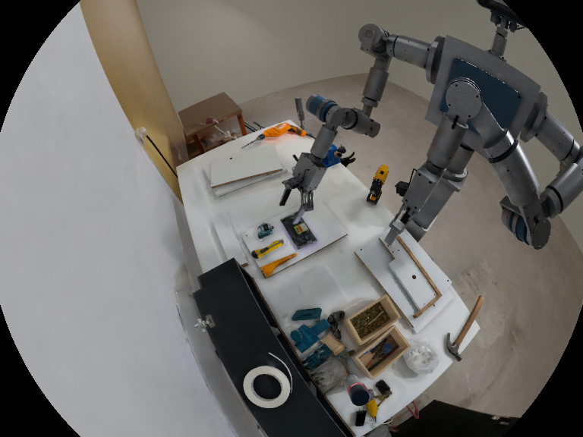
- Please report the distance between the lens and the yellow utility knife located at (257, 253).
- Around 81.8 cm.
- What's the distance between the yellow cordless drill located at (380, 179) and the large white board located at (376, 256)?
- 31.2 cm or so.
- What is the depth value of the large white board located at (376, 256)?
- The large white board located at (376, 256) sits about 76.5 cm away.
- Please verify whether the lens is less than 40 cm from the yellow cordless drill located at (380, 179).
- no
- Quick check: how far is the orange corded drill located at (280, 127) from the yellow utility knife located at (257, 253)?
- I get 84.5 cm.
